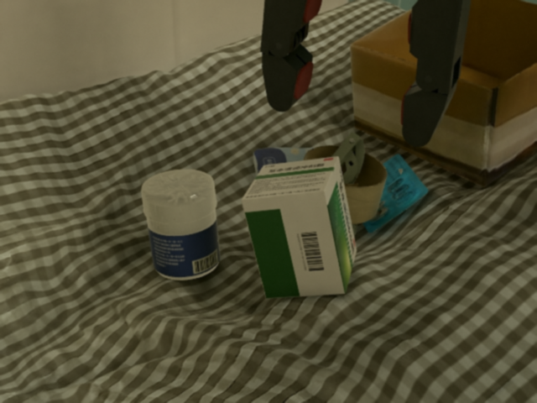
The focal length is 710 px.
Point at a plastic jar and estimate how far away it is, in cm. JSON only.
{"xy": [182, 253], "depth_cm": 60.3}
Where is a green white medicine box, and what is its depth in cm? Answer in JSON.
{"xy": [299, 222], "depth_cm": 53.8}
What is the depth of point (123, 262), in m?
0.653
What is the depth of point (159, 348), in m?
0.541
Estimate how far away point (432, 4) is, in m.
0.541
